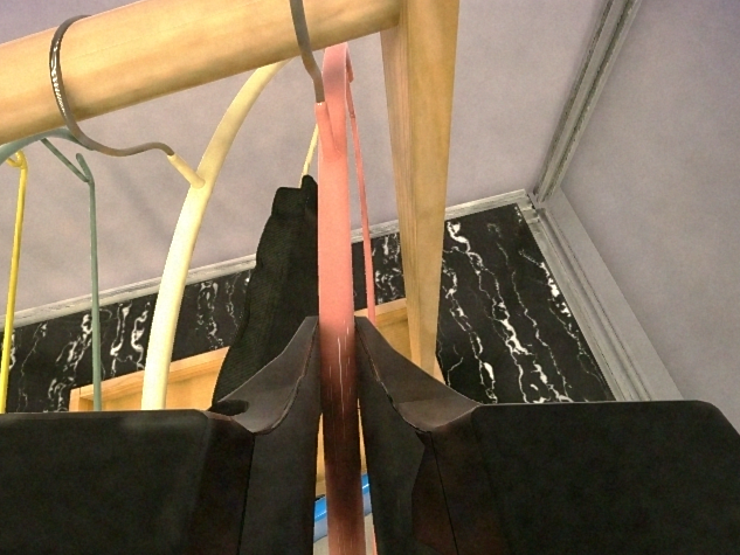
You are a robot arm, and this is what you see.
Any idea how far the cream hanger near (179,259) is from the spot at pixel (706,375)? Answer in a sentence.
=> That's roughly 64.4 cm.
Roughly how far is the yellow hanger near (11,299) from the pink hanger near (334,221) in the actual scene? Tell me briefly.
=> Roughly 32.3 cm in a straight line.
What's the camera's distance to the yellow hanger near (11,299)? Answer in a sentence.
=> I'd estimate 30.9 cm.
how much further is the cream hanger near (179,259) than the pink hanger near (334,221) from the cam
Tell me briefly.
=> Close to 5.0 cm.
Is the spot at pixel (95,50) or the spot at pixel (706,375) the nearer one? Answer in a sentence.
=> It's the spot at pixel (95,50).
closer to camera: the spot at pixel (284,123) or the spot at pixel (357,40)? Tell me briefly.
=> the spot at pixel (357,40)
What's the difference between how far the spot at pixel (665,143) is and how far the spot at pixel (150,70) is from the camera? Tell me briefly.
=> Roughly 39.2 cm farther from the camera.
